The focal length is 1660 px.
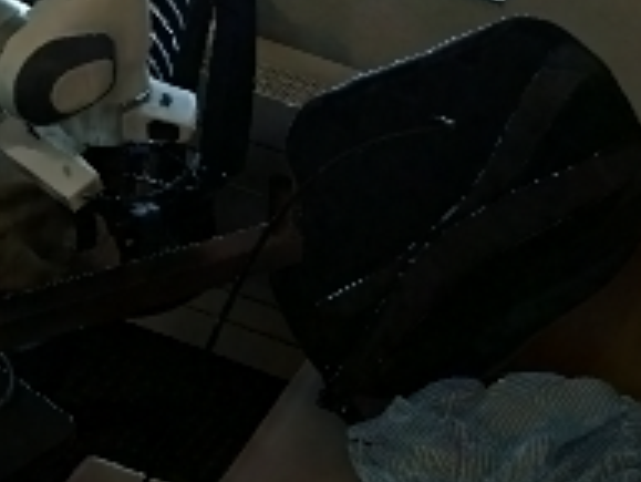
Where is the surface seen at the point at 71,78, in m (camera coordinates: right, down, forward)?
(-0.220, -0.145, 1.519)

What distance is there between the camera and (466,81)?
176.5 cm

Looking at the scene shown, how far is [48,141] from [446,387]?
50.3 centimetres

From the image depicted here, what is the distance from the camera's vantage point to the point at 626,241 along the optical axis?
5.709ft

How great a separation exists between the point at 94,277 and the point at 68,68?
28.46 inches

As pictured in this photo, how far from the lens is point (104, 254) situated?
1.943 m

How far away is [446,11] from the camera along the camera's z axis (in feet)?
6.639

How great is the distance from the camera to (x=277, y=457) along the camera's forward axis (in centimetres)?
177.2

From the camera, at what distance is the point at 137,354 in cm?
248.7

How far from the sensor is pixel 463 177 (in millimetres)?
1770

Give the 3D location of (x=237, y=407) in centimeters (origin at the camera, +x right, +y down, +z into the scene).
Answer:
(-11.8, 23.9, 241.7)

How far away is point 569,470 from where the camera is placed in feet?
5.536
